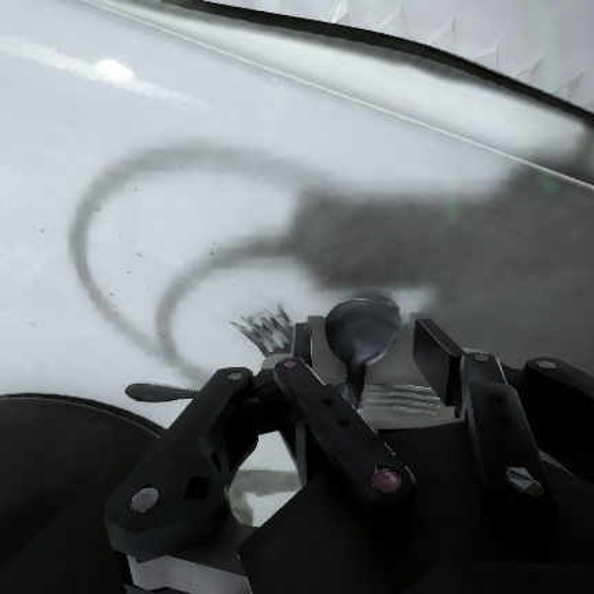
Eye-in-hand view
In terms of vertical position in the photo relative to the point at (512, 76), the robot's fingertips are further down.
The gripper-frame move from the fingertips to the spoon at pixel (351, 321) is 2 mm to the left, 0 mm up and 17 mm forward.
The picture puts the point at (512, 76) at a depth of 144 mm.
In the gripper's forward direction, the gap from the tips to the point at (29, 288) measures 13 mm.
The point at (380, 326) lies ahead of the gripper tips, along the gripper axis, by 16 mm.
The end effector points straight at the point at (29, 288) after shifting 161 mm to the left and 20 mm up.
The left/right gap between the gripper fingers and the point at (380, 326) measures 13 mm to the right.
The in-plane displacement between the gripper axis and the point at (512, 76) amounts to 58 mm to the right and 111 mm up.
